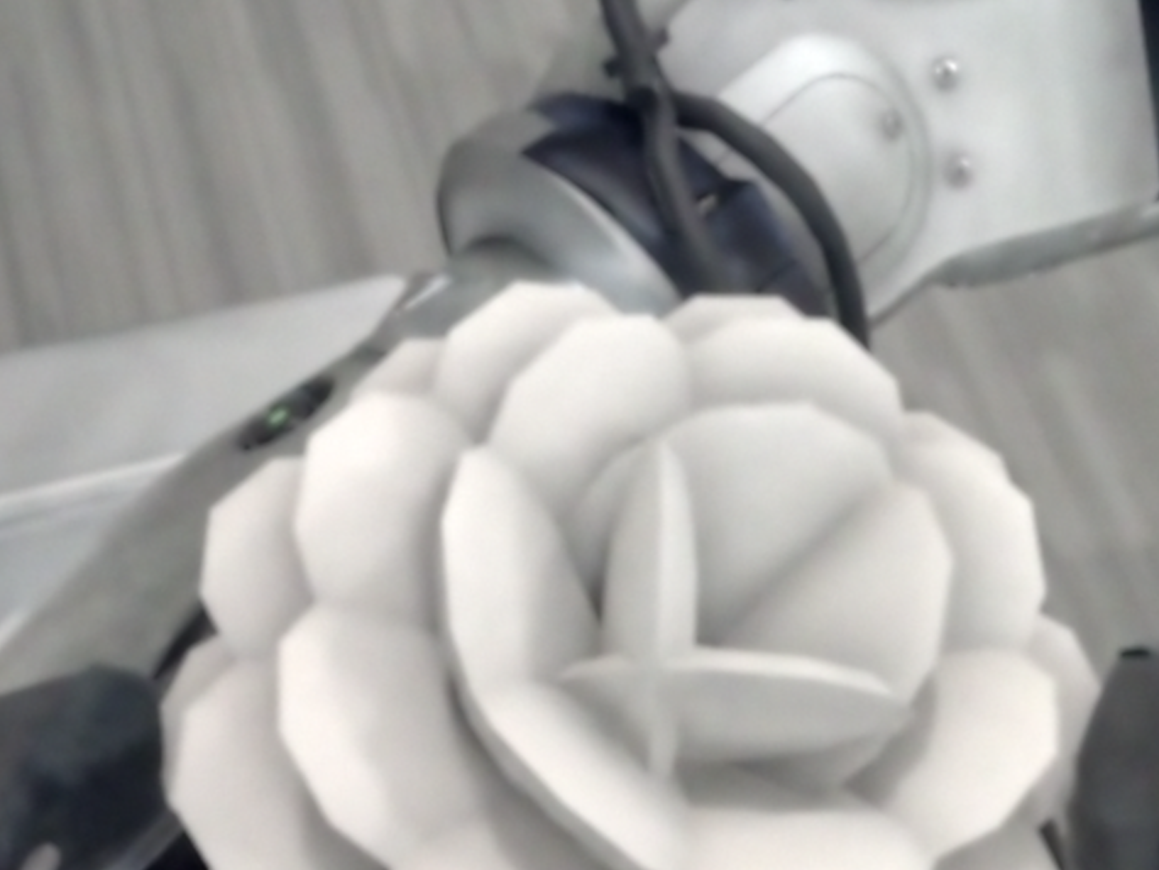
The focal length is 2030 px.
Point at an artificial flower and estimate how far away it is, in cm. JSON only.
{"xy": [583, 609], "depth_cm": 11.3}
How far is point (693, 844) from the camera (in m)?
0.10
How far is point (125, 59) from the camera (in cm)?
150.5
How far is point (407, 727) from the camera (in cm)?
10.6
